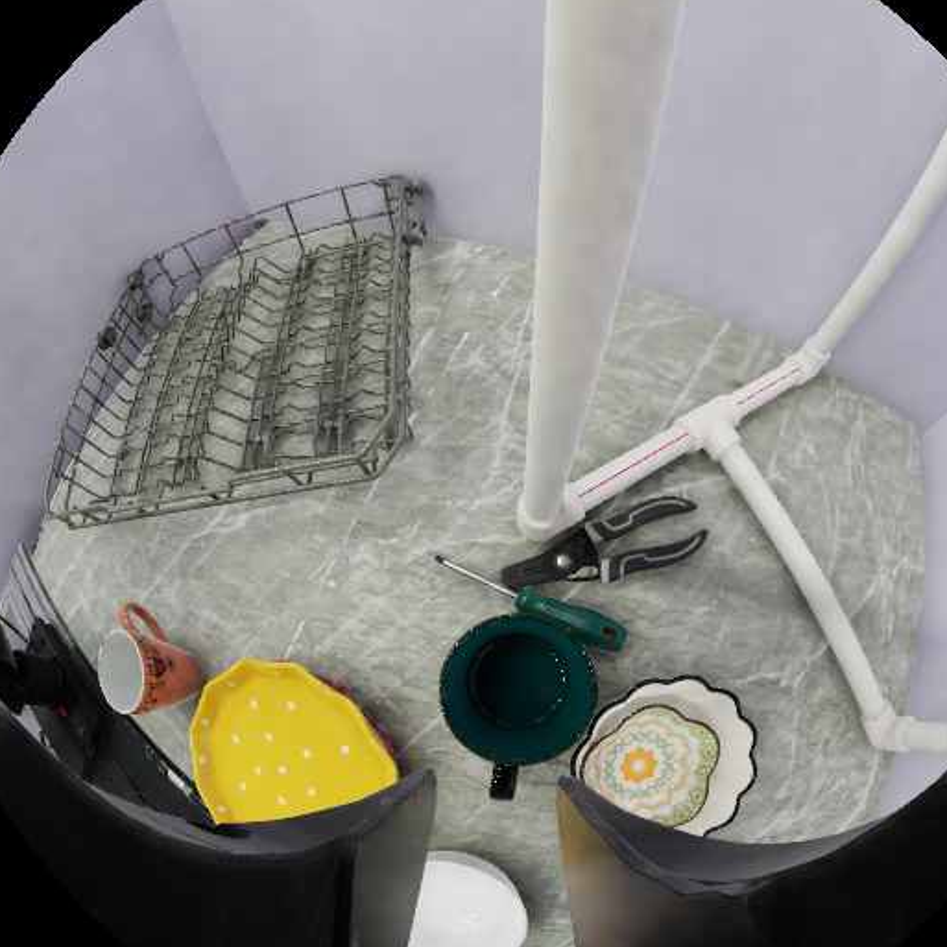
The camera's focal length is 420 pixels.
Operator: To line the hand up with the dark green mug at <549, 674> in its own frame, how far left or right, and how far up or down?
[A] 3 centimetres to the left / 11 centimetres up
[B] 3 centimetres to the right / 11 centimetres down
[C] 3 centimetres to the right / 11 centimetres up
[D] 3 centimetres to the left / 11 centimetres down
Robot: B
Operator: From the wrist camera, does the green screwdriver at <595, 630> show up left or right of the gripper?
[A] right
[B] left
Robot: A
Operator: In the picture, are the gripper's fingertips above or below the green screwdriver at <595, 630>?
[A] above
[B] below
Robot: B
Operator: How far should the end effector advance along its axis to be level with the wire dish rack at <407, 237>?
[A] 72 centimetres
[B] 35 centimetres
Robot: B
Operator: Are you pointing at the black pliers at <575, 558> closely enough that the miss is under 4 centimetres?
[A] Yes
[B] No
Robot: B
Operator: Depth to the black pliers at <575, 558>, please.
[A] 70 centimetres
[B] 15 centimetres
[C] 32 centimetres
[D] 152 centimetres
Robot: C
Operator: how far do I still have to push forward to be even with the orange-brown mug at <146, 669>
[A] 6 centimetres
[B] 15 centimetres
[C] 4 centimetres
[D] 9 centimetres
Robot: D
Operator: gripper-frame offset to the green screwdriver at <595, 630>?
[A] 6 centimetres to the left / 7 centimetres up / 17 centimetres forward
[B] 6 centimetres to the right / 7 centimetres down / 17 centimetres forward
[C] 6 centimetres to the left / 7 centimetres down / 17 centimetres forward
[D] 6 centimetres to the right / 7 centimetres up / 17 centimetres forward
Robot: B
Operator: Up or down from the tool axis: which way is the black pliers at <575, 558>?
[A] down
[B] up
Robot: A
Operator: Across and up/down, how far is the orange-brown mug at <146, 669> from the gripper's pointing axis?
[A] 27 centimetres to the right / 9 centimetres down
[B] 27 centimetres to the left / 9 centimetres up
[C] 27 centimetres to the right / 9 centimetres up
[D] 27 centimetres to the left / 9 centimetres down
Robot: D
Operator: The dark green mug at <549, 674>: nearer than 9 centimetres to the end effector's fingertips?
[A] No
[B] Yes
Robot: A
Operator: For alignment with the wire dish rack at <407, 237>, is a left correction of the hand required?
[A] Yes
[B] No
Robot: A
